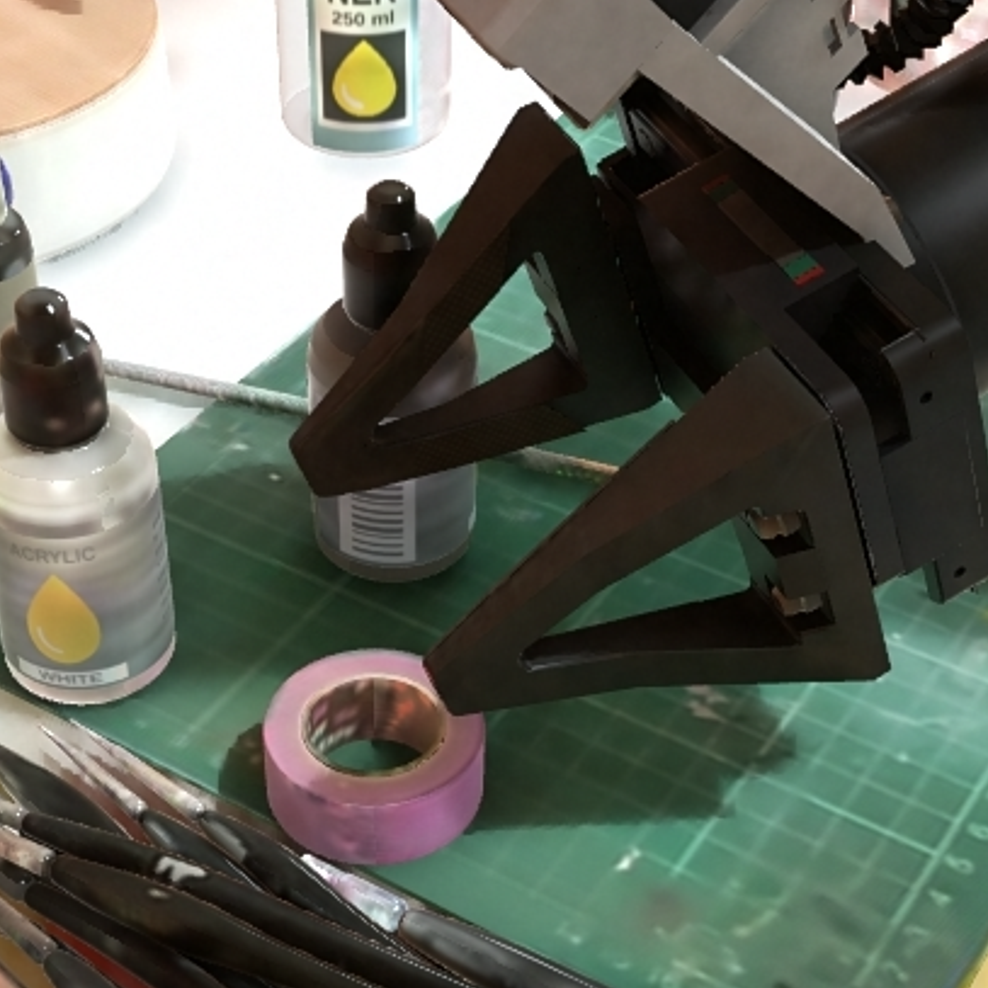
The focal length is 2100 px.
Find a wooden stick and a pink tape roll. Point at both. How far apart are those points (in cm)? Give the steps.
Wooden stick: at (195, 384), depth ≈ 50.6 cm
Pink tape roll: at (411, 712), depth ≈ 41.5 cm
Gap in the image plane ≈ 9.2 cm
Depth gap = 50.6 - 41.5 = 9.1 cm
Distance = sqrt(gap in the image plane^2 + depth gap^2) = sqrt(9.2^2 + 9.1^2) = 12.9 cm
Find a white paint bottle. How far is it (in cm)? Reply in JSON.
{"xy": [47, 598], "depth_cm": 40.9}
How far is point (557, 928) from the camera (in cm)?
38.8
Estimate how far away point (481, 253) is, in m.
0.389
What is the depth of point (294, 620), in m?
0.450
